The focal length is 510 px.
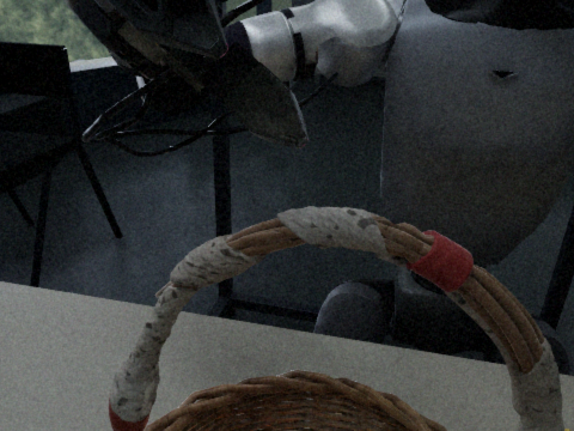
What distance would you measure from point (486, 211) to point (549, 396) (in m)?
0.391

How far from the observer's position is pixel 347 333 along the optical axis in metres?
0.681

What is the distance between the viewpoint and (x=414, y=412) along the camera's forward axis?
30.3 cm

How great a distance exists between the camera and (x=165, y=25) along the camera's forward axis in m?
0.162

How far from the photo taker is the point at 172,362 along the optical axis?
1.589 ft

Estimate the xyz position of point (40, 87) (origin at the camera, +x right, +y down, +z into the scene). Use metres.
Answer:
(-0.892, -0.460, 1.838)

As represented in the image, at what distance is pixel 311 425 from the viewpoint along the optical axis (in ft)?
1.145

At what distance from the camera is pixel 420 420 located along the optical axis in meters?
0.297

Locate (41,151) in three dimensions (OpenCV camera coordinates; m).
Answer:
(-0.852, -0.222, 1.765)

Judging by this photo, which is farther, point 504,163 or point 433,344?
point 433,344

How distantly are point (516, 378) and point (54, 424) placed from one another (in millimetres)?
374

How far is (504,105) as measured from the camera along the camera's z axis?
46.5 centimetres

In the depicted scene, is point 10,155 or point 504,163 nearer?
point 504,163

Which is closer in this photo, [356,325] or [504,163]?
[504,163]

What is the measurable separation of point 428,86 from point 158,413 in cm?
37.8

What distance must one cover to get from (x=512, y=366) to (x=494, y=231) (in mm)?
414

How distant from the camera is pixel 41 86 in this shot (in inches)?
72.25
